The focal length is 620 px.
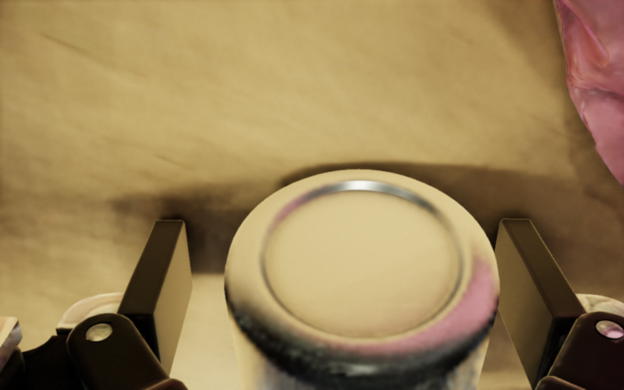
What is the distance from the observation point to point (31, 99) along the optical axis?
0.410ft

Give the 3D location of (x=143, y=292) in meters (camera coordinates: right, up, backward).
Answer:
(-0.034, -0.020, -0.124)

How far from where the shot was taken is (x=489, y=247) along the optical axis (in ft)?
0.388

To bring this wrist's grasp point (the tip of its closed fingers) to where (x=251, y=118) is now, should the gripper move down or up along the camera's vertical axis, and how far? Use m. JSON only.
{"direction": "up", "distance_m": 0.025}

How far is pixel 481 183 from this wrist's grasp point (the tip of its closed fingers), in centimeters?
4.0

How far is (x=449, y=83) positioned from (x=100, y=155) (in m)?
0.076

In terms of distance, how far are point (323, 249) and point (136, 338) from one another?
0.124 ft

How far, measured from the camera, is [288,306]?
0.110 metres

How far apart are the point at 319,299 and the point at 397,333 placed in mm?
15

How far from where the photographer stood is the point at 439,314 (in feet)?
0.346

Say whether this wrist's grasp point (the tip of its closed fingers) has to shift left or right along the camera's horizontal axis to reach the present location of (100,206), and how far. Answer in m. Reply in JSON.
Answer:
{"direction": "left", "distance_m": 0.058}

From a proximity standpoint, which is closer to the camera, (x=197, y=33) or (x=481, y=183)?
(x=197, y=33)

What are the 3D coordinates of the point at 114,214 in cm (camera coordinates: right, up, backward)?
(-4.8, -0.5, -14.9)

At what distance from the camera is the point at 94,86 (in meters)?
0.123

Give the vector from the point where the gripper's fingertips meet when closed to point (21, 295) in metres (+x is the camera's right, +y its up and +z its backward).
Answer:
(-0.090, -0.019, -0.010)

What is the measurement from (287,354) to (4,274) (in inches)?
4.00

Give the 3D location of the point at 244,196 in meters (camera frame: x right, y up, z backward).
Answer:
(-0.016, 0.000, -0.145)

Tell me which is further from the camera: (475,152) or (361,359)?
(475,152)

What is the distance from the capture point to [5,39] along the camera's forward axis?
11.5cm

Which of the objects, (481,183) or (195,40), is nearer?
(195,40)

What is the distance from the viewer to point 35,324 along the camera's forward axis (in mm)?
184

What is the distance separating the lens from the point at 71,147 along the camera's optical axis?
13.4 centimetres

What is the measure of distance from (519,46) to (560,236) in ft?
0.196

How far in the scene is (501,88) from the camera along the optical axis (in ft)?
0.403

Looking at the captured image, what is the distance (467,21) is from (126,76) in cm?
6.6
